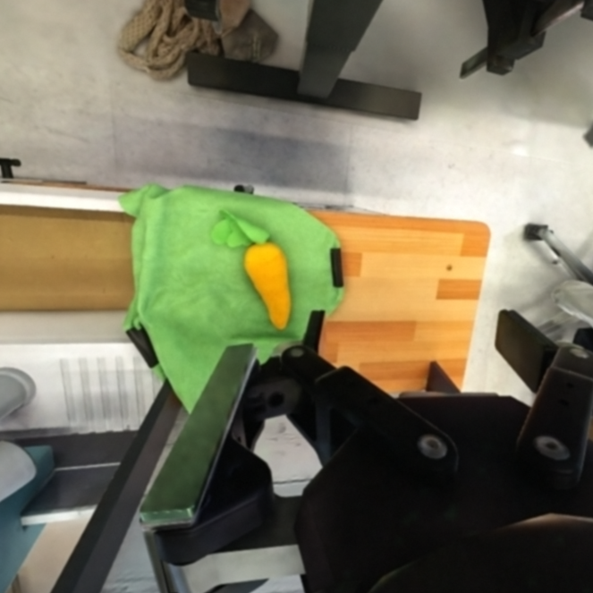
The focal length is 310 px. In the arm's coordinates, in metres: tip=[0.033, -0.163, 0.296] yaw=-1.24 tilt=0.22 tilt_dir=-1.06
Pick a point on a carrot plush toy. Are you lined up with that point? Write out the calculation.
Carrot plush toy: pixel (260, 256)
Going straight down, the gripper lands at: (338, 247)
Error right in the image ≈ -0.087 m
Error up in the image ≈ 0.000 m
Image right, in the arm's axes = (cos(yaw), sin(yaw)) = (cos(-1.24), sin(-1.24)) = (0.325, -0.946)
Image up, in the arm's axes = (-sin(yaw), cos(yaw)) = (0.946, 0.325)
Move = error right × image right + error up × image up = -0.087 × (0.325, -0.946) + 0.000 × (0.946, 0.325) = (-0.028, 0.082) m
Goal = tip + move = (0.033, -0.163) + (-0.028, 0.082) = (0.005, -0.081) m
Length of the move = √((-0.028)² + 0.082²) = 0.087 m
Lined up (within 0.02 m)? 0.087 ≥ 0.02, so no
